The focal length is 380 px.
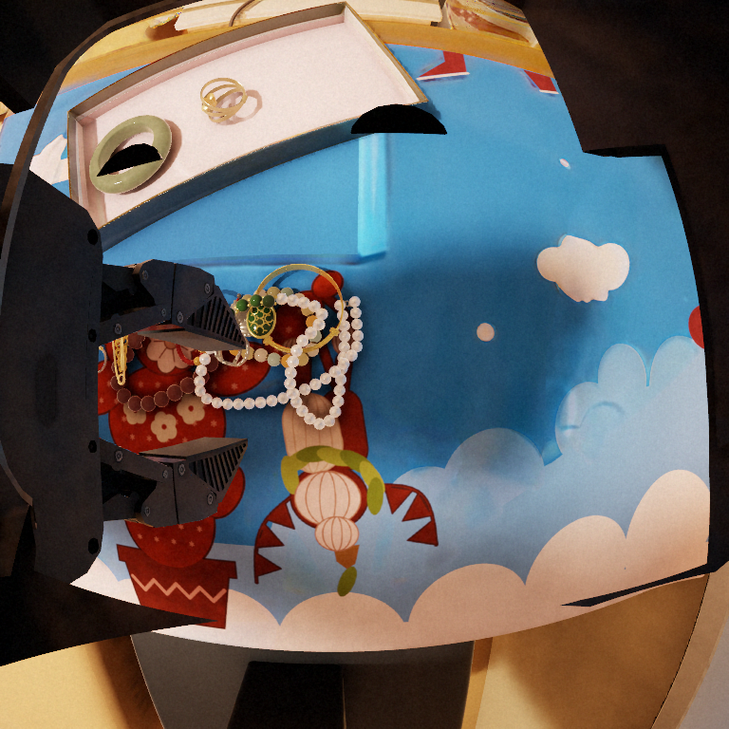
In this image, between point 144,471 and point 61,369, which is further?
point 144,471

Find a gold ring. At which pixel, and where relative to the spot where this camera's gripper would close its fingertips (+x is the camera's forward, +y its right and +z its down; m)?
[207, 108], offset (0.045, -0.054, -0.230)

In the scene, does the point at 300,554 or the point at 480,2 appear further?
the point at 480,2

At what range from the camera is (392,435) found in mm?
253

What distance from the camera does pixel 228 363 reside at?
9.32 inches

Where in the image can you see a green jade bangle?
(124,128)

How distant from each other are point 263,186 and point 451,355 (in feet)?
0.626

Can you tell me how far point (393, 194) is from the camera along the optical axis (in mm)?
269

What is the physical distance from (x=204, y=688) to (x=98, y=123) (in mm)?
804

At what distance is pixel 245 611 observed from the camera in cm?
23.3

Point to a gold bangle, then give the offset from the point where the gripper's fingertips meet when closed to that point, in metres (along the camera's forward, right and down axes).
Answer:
[286, 269], offset (0.046, 0.024, -0.081)

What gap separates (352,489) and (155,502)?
0.157m

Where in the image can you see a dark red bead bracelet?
(150, 401)

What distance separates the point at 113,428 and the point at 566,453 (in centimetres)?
34.6

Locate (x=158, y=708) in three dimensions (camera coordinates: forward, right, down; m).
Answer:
(0.414, -0.378, 0.632)

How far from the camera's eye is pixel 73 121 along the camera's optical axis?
9.43 inches

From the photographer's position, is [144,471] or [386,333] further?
[386,333]

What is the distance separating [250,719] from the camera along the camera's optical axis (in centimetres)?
31.1

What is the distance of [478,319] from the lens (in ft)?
0.865

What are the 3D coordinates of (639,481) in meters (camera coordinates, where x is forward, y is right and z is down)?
(0.261, 0.242, 0.103)

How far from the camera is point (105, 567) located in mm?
228

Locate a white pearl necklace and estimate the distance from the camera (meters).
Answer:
[257,306], 0.229 meters
